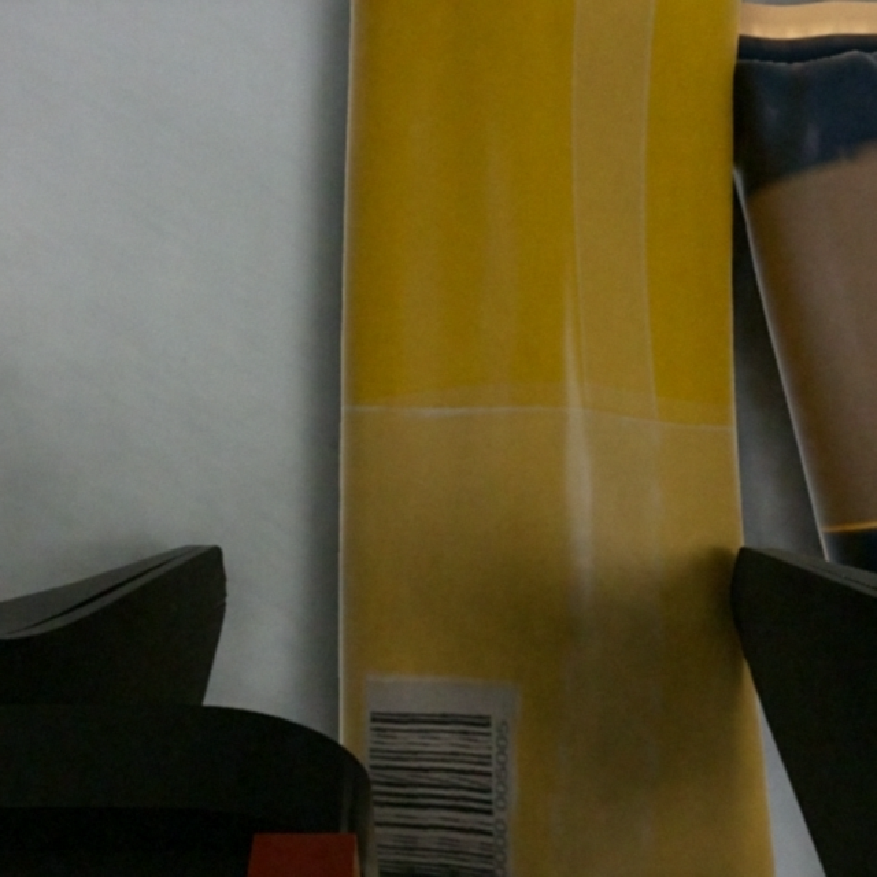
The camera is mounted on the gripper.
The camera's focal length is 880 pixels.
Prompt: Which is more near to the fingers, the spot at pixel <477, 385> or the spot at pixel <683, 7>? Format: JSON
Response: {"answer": "spot at pixel <477, 385>"}

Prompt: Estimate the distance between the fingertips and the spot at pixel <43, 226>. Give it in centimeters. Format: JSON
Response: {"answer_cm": 12}

